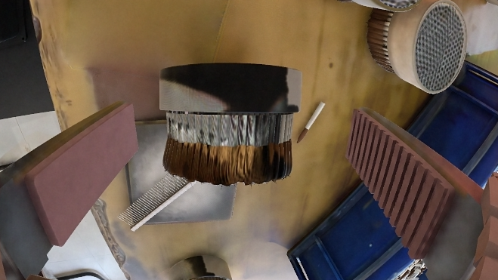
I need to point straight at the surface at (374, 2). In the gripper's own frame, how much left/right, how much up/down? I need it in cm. right 8.1 cm, up 6.3 cm
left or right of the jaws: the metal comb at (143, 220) left
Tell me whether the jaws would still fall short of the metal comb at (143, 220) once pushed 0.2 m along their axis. no
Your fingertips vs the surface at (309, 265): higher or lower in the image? higher
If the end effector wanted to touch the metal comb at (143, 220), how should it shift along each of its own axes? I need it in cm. left 9.2 cm, down 12.6 cm, forward 8.1 cm
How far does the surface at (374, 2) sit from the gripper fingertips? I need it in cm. 11.9 cm
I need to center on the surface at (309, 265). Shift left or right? right
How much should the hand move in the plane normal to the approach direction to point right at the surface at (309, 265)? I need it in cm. right 9.0 cm, down 22.7 cm
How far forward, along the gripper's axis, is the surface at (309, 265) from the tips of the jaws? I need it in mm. 125 mm
